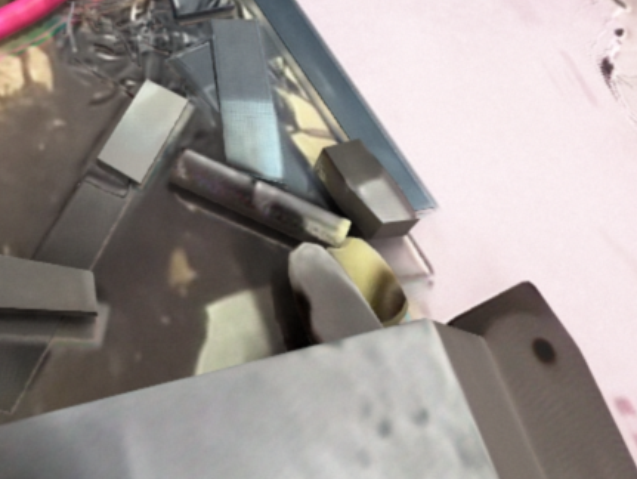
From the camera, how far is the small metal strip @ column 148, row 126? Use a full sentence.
By my estimate, the small metal strip @ column 148, row 126 is 25.6 cm from the camera.
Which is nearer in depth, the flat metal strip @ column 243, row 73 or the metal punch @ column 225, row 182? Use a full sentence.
The nearer to the camera, of the flat metal strip @ column 243, row 73 and the metal punch @ column 225, row 182, is the metal punch.
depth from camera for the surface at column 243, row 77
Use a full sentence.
The surface at column 243, row 77 is at a depth of 28.0 cm.
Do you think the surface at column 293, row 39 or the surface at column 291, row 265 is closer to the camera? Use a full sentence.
Of the surface at column 293, row 39 and the surface at column 291, row 265, the camera is closer to the surface at column 291, row 265.
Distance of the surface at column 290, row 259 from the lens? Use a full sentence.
The z-distance from the camera to the surface at column 290, row 259 is 23.3 cm.
